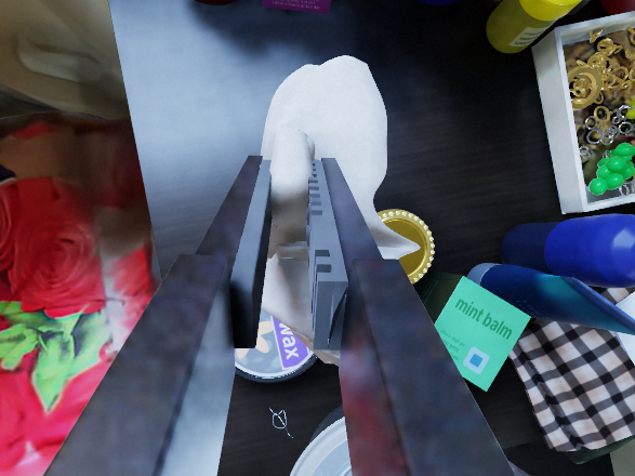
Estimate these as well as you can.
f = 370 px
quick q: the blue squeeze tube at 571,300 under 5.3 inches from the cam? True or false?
False.
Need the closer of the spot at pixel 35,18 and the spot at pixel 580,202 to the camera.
spot at pixel 580,202
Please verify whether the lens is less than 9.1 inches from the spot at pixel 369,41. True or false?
False.
